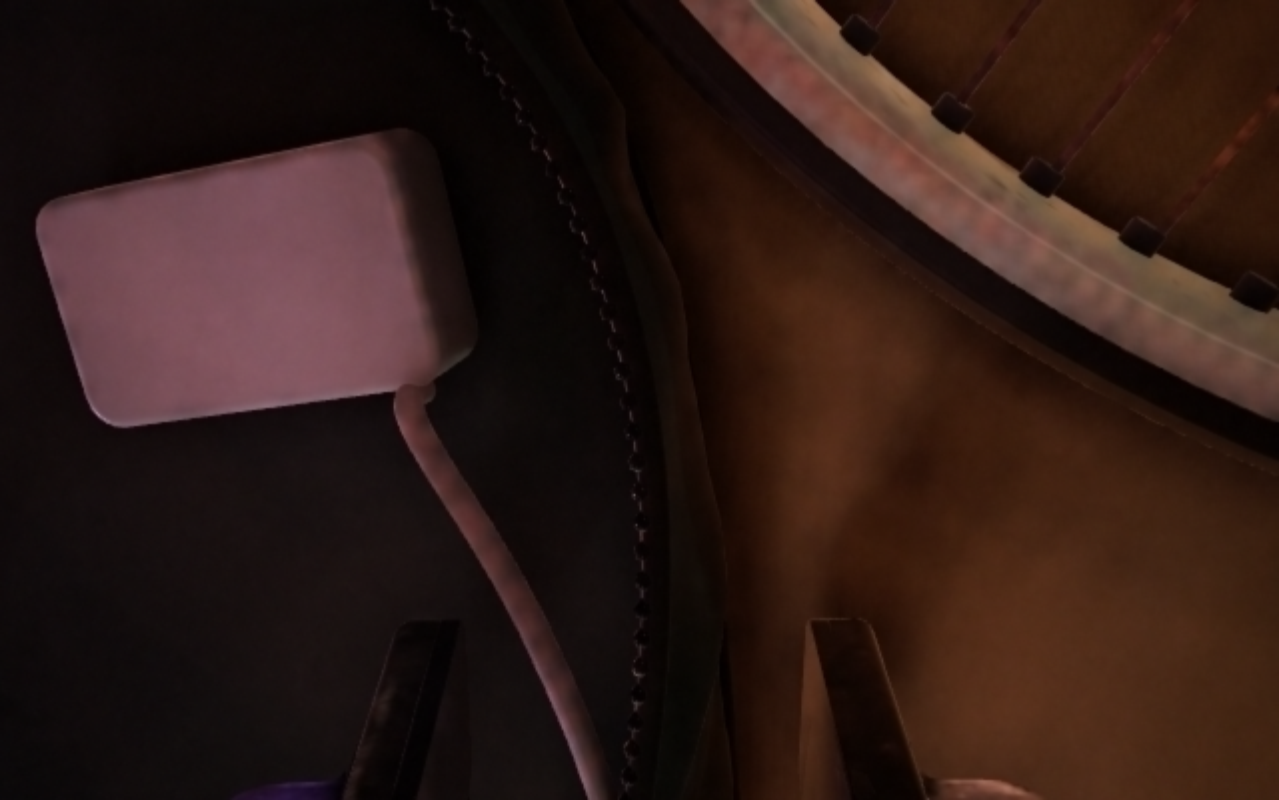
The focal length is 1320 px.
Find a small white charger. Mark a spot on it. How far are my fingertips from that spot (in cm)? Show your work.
Where the fingertips would meet: pixel (633, 686), depth ≈ 14.6 cm
Small white charger: pixel (184, 309), depth ≈ 14.2 cm
Ahead = object depth − fingertip depth = 14.2 − 14.6 = -0.4 cm
Right of the fingertips ≈ -4.8 cm
Down from the fingertips ≈ -4.1 cm
Total distance = √(ahead² + right² + down²) = √((-0.4)² + (-4.8)² + (-4.1)²) = 6.3 cm
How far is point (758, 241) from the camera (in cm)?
14.0
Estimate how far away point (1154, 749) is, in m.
0.145
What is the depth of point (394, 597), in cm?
16.0
